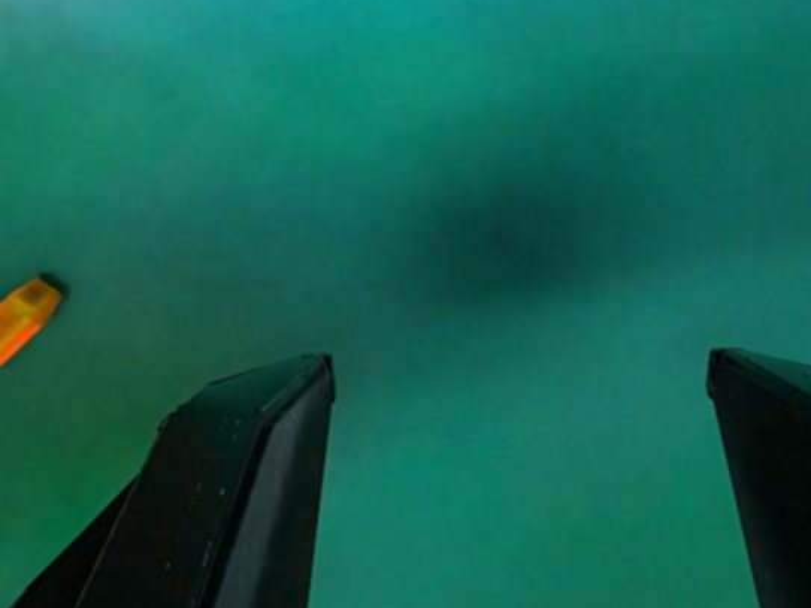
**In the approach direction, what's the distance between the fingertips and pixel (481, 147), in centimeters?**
around 2.4 centimeters

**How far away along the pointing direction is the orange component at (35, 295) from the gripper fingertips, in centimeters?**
around 2.1 centimeters

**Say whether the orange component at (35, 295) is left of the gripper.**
yes

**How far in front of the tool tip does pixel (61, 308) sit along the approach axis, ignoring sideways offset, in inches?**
around 0.9 inches

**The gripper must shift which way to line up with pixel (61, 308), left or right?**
left

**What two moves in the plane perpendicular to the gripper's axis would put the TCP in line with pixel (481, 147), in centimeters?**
left: 0.4 centimeters, then up: 1.8 centimeters

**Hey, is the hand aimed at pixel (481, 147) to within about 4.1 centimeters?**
yes

